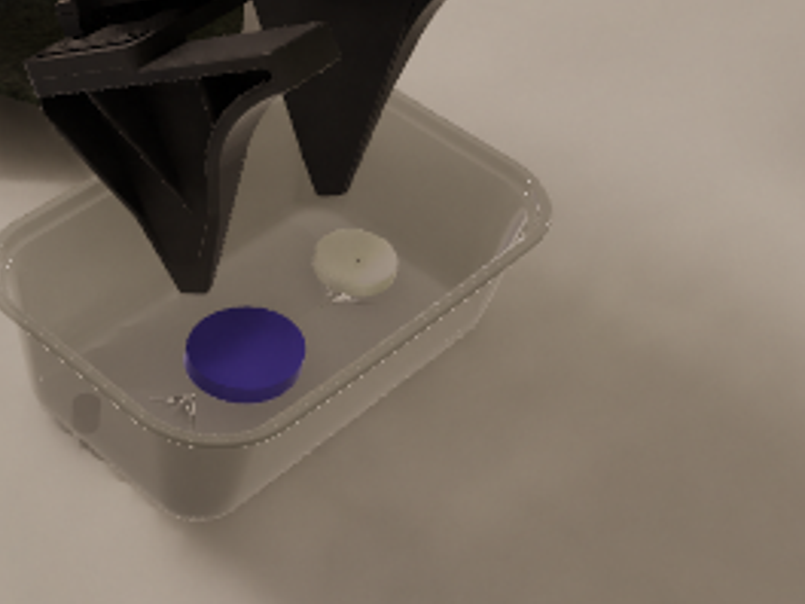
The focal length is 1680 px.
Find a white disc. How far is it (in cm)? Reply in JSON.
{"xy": [361, 254], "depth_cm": 58.4}
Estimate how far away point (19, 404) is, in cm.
52.8
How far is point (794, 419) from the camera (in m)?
0.55
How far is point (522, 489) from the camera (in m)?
0.52
